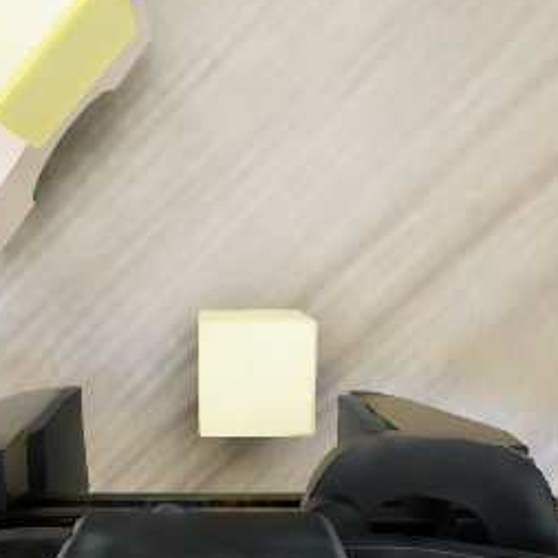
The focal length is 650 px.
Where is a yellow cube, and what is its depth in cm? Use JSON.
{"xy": [241, 380], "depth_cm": 15.9}
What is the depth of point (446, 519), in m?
0.08
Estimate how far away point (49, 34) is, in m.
0.09
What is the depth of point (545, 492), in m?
0.07
